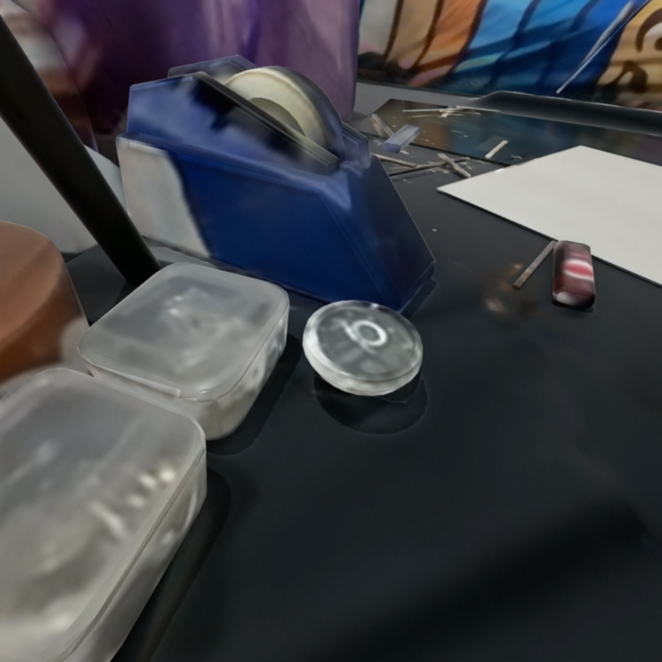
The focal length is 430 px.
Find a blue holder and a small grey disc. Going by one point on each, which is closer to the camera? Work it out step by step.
Blue holder: pixel (260, 197), depth ≈ 22.3 cm
Small grey disc: pixel (385, 363), depth ≈ 16.7 cm
Depths: 16.7 < 22.3
Answer: small grey disc
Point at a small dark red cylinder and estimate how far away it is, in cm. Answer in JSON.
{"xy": [567, 278], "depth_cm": 25.0}
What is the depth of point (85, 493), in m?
0.117
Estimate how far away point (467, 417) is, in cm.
18.2
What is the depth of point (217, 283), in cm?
20.0
